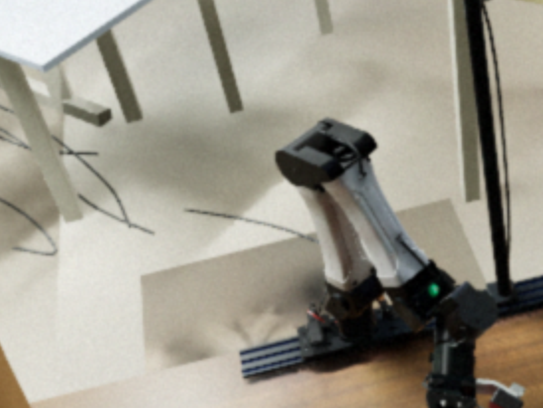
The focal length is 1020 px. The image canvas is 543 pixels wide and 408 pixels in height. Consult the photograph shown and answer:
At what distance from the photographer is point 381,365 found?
5.373 ft

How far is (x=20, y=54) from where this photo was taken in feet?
8.794

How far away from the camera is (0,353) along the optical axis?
1.624 metres

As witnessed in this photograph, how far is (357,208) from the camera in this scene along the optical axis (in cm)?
138.4

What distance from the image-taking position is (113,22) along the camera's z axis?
2744 millimetres
